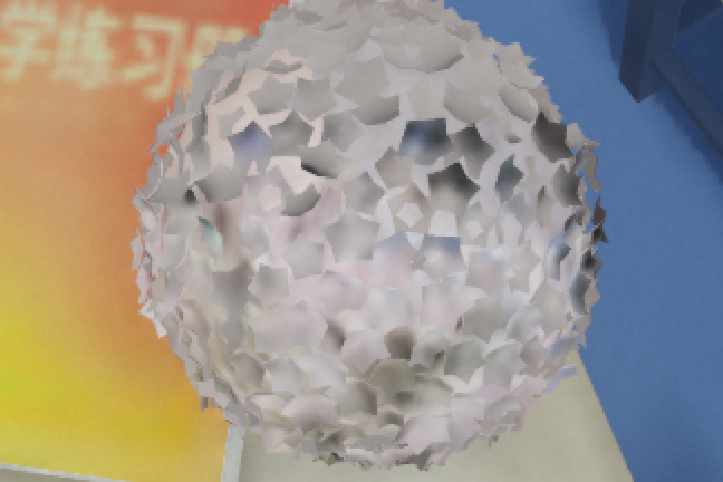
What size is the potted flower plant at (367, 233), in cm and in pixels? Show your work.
Real span ≈ 12.5 cm
Endpoints: (322, 459), (414, 0)
Apparent span = √((414 - 322)² + (459 - 0)²) = 468 px
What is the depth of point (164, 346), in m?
0.514
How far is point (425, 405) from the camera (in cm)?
38.5
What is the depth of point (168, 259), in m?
0.397
